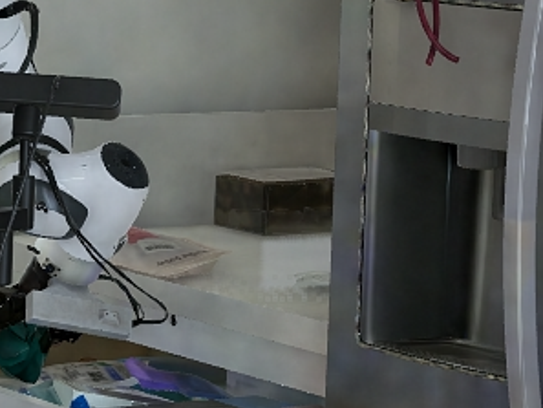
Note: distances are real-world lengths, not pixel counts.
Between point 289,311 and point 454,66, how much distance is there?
0.540 m

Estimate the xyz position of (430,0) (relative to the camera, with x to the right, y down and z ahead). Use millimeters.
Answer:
(166, -212, 3599)

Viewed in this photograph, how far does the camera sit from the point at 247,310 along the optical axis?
407.0cm

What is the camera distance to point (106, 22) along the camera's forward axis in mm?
4615

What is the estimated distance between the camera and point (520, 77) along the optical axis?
341.0cm

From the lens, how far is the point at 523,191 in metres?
3.410

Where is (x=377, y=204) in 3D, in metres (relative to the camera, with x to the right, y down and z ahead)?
(0.115, 0.000, 3.732)

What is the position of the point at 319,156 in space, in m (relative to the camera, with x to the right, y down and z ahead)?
(0.067, -0.067, 4.835)

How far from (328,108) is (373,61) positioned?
3.789 feet

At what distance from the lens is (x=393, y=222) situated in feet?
12.292

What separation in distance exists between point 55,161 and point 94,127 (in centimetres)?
56.4

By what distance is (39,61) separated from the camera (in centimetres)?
456.0

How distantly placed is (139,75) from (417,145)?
97.2 cm

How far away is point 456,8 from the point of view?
11.698 feet

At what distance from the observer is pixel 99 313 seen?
412.9cm

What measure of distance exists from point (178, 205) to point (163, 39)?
229 mm

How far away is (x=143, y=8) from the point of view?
4647 millimetres

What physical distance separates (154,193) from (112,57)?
0.196 metres
